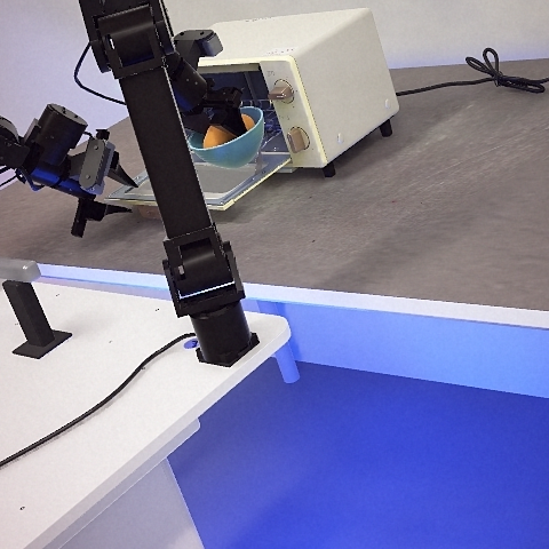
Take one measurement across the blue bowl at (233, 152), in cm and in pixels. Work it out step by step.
Actual size ≈ 10.4 cm
Edge pixels: (200, 158), (264, 125)
Size in the image = √((264 - 200)² + (158 - 125)²) = 72 px
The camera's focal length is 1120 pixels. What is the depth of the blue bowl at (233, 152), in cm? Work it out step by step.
Depth = focal length · actual size / size in the image = 1120 · 10.4 / 72 = 161.8 cm
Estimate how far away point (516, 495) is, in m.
2.116
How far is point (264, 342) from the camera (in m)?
1.308
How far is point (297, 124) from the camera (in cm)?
167.4
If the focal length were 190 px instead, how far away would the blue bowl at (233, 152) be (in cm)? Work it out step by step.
Depth = focal length · actual size / size in the image = 190 · 10.4 / 72 = 27.4 cm
